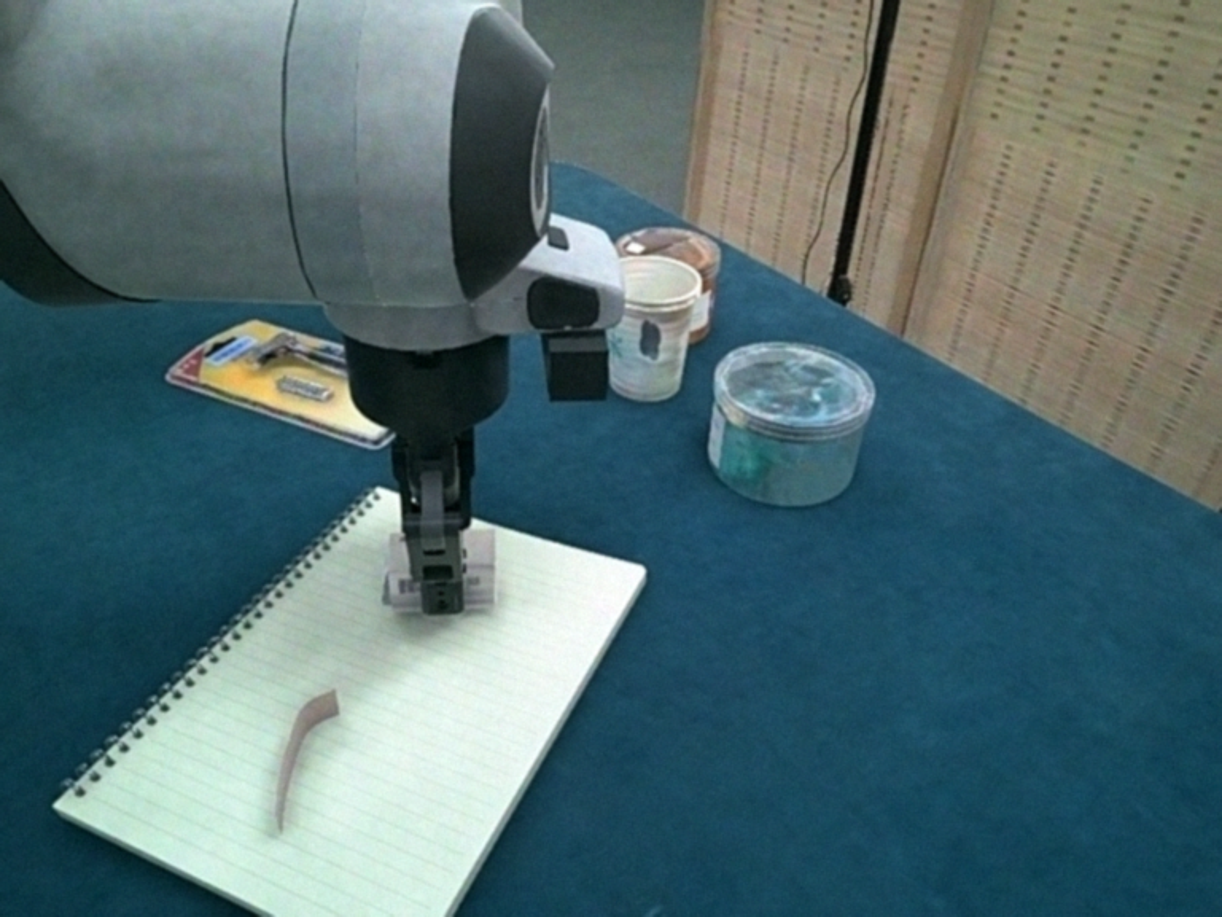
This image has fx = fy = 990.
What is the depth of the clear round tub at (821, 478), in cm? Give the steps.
Real span: about 9.5 cm
Edge pixels: (708, 447), (852, 472)
Span in the image = sqrt((852 - 708)^2 + (472 - 447)^2) = 146 px
Distance from the camera = focal length * real span / span in the image = 990 * 9.5 / 146 = 64.4 cm
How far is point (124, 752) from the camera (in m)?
0.457
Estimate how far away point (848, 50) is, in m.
1.318
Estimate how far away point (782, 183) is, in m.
1.492
